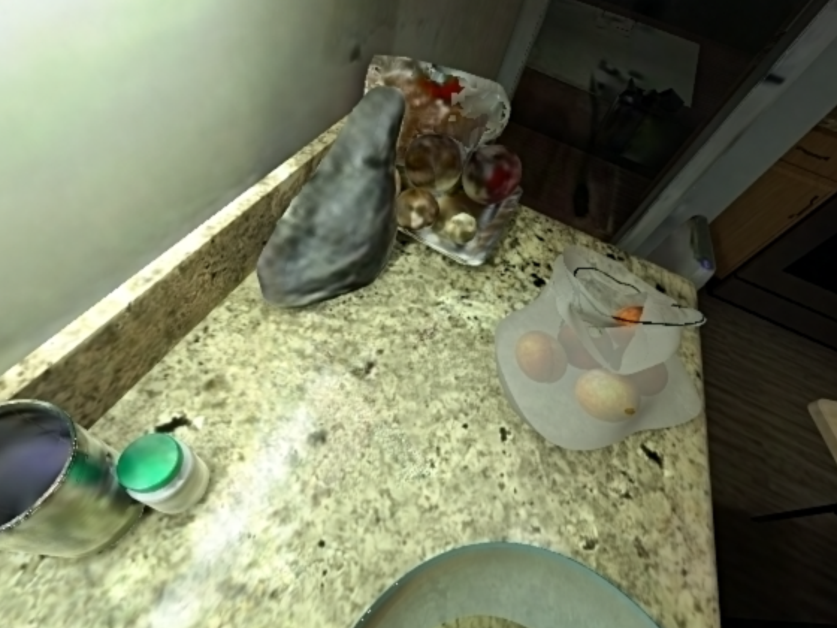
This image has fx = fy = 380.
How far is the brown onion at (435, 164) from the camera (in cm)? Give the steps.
Physical size ≈ 9.6 cm
Edges: (405, 164), (462, 164)
Apparent size = 462 − 405 = 57 px
Depth = focal length × physical size ÷ apparent size = 380 × 9.6 ÷ 57 = 64.0 cm
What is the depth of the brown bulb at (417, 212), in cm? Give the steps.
Physical size ≈ 6.4 cm
Edges: (416, 188), (419, 231)
Apparent size = √((419 − 416)² + (231 − 188)²) = 43 px
Depth = focal length × physical size ÷ apparent size = 380 × 6.4 ÷ 43 = 56.6 cm
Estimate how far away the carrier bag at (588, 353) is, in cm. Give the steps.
Physical size ≈ 25.7 cm
Edges: (517, 310), (693, 418)
Apparent size = √((693 − 517)² + (418 − 310)²) = 206 px
Depth = focal length × physical size ÷ apparent size = 380 × 25.7 ÷ 206 = 47.4 cm
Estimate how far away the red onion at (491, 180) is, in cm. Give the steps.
Physical size ≈ 9.6 cm
Edges: (491, 145), (491, 204)
Apparent size = 204 − 145 = 59 px
Depth = focal length × physical size ÷ apparent size = 380 × 9.6 ÷ 59 = 61.8 cm
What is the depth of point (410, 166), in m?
0.636
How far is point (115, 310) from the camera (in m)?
0.339
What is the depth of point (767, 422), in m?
1.673
